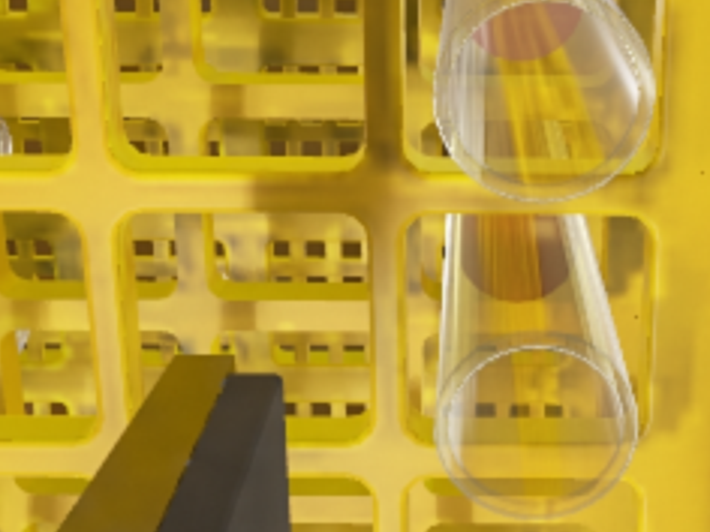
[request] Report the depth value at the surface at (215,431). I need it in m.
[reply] 0.074 meters
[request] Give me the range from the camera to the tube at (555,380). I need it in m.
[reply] 0.101 meters
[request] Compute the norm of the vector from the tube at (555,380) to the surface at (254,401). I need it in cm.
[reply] 3.1 centimeters
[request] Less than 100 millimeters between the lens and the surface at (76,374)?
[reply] no
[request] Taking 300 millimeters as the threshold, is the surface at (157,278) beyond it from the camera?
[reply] no
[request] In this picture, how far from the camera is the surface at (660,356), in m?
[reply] 0.097 meters
